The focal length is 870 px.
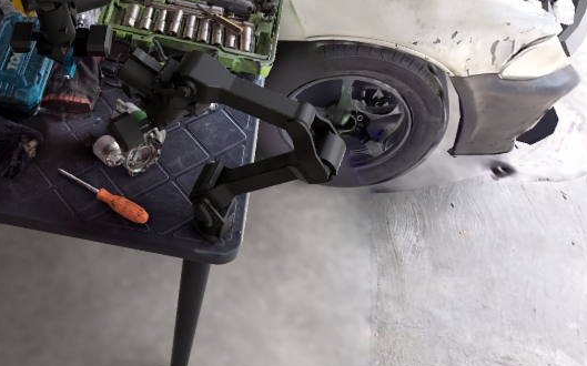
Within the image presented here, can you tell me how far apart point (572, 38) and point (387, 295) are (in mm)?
910

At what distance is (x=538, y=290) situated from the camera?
2616 millimetres

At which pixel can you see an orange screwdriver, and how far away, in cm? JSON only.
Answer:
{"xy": [131, 211], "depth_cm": 163.3}

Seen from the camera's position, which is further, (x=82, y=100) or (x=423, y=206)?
(x=423, y=206)

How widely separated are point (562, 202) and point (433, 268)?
56.7 centimetres

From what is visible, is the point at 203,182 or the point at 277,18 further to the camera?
the point at 277,18

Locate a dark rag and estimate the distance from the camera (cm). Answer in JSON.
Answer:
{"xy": [10, 149], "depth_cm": 167.2}

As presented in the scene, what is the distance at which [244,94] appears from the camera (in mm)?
1367

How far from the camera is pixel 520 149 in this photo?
2.93 metres

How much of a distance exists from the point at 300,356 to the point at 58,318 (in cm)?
62.6

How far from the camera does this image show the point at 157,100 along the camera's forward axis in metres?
1.44

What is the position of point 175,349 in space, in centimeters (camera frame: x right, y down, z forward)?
(-27.4, 38.8, 204.2)

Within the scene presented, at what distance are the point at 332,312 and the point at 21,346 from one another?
0.81m

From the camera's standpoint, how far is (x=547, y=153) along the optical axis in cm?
295.0

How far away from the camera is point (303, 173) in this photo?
1.43 metres

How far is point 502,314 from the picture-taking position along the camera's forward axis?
2.53 m

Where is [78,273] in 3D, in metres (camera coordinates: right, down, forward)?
(-0.564, 0.237, 2.285)

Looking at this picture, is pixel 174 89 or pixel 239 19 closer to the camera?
pixel 174 89

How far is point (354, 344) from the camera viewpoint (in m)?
2.36
